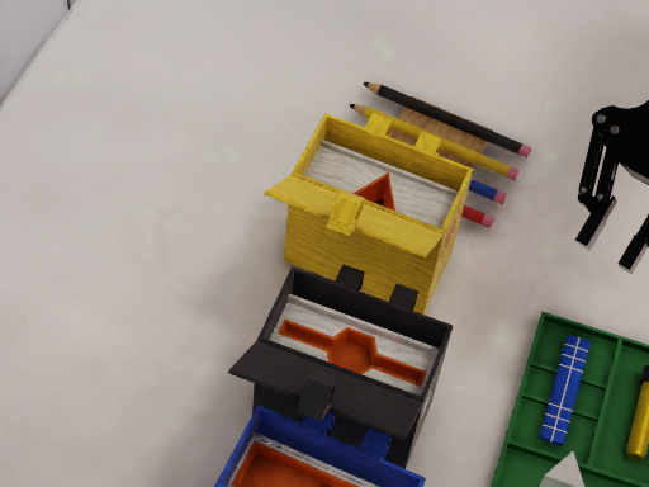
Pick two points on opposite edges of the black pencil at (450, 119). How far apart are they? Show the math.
Physical span ≈ 12.9 cm
Edges: (364, 83), (529, 153)
Span in pixels = √((529 - 364)² + (153 - 83)²) = 179 px
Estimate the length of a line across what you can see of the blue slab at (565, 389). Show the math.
Physical span ≈ 1.6 cm
Edges: (552, 386), (576, 393)
Span in pixels = √((576 - 552)² + (393 - 386)²) = 25 px
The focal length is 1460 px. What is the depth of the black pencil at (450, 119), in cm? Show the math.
Depth = focal length · physical span / span in pixels = 1460 · 12.9 / 179 = 105.2 cm
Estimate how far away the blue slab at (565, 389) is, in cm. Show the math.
Depth = focal length · physical span / span in pixels = 1460 · 1.6 / 25 = 93.4 cm
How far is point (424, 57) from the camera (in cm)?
108.9
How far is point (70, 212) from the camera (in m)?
0.99
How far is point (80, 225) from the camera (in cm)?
98.5
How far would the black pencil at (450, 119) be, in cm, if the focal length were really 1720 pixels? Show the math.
Depth = focal length · physical span / span in pixels = 1720 · 12.9 / 179 = 124.0 cm
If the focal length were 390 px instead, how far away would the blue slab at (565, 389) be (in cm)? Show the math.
Depth = focal length · physical span / span in pixels = 390 · 1.6 / 25 = 25.0 cm
